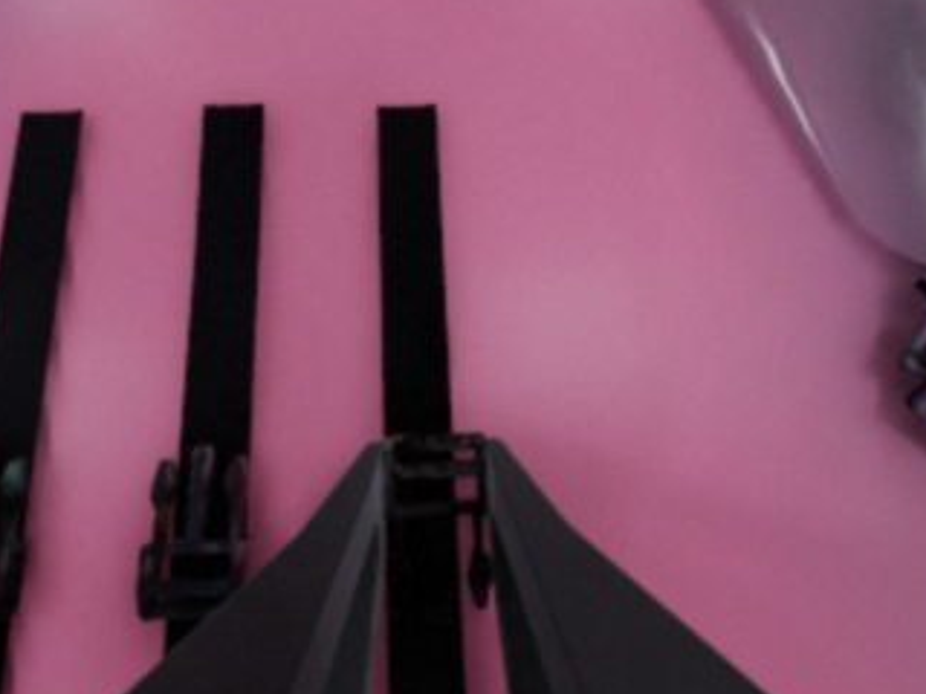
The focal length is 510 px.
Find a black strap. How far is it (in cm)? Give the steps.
Location: (412, 137)
Edge pixels: (379, 271), (445, 269)
Size in pixels = √((445 − 379)² + (271 − 269)²) = 66 px
Real size ≈ 1.7 cm
Distance = focal length × real size ÷ size in pixels = 510 × 1.7 ÷ 66 = 13.1 cm
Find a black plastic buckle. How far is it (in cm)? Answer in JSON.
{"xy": [481, 576], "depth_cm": 10.0}
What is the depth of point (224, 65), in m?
0.15
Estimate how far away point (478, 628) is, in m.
0.12
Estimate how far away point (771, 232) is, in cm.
14.1
